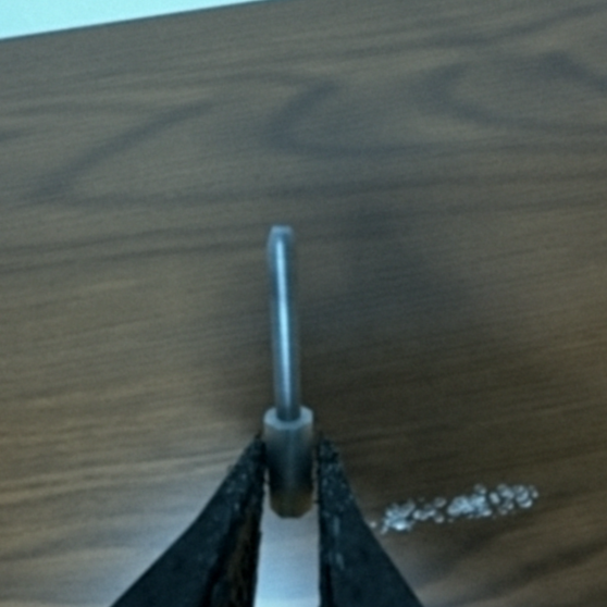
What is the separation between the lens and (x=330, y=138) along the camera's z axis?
21.8 centimetres

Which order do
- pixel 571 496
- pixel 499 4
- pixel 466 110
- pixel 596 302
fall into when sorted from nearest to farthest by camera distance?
1. pixel 571 496
2. pixel 596 302
3. pixel 466 110
4. pixel 499 4

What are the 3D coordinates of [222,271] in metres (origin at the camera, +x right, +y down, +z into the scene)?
(-0.044, -0.013, 0.197)

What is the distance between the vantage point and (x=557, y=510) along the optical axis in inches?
5.70

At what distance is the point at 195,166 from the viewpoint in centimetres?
21.9

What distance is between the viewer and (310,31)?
0.243m

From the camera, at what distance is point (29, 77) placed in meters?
0.247

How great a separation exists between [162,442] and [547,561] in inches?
7.66

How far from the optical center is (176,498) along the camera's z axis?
160 millimetres

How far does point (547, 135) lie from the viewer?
20.8 cm

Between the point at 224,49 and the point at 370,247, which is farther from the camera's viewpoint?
the point at 224,49

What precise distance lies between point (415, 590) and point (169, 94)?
0.993ft

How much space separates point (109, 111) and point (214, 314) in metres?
0.144

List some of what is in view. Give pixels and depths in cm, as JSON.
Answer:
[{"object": "pin", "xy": [288, 426], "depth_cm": 8.7}]

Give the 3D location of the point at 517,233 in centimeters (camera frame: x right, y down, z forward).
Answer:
(11.6, -3.4, 19.1)

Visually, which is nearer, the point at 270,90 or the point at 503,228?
the point at 503,228

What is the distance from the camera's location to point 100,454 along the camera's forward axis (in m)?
0.170

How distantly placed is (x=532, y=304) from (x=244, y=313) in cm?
15.2
